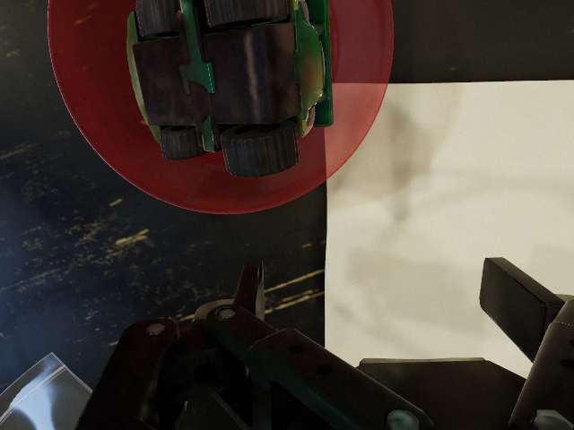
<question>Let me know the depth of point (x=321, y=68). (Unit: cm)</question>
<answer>13.6</answer>
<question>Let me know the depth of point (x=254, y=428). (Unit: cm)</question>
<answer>9.7</answer>
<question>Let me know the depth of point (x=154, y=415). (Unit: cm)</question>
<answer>8.6</answer>
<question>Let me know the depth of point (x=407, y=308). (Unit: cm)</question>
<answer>21.6</answer>
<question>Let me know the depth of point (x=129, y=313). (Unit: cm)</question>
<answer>22.1</answer>
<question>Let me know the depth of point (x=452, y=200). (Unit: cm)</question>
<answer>20.0</answer>
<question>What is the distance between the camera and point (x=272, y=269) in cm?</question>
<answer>21.3</answer>
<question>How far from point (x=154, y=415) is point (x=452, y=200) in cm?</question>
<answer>16.8</answer>
